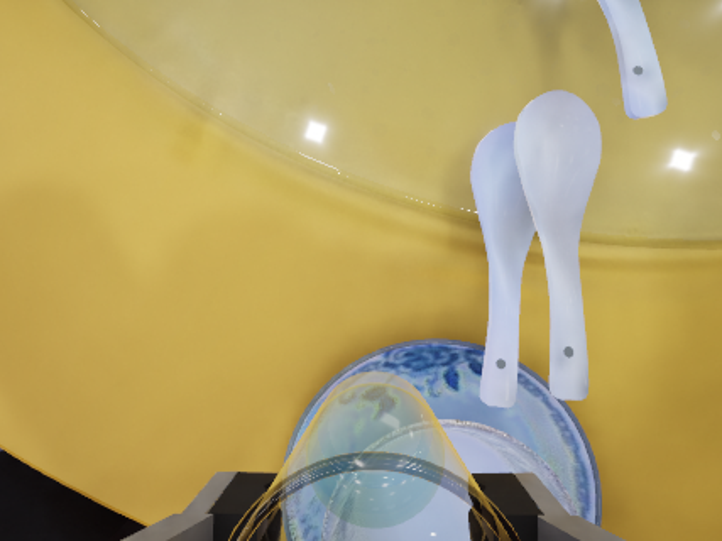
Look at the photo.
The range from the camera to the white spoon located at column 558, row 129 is 15 centimeters.
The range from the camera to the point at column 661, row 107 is 14 centimeters.
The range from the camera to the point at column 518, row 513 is 6 centimeters.
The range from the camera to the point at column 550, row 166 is 15 centimeters.
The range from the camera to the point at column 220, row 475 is 8 centimeters.
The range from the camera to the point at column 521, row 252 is 15 centimeters.
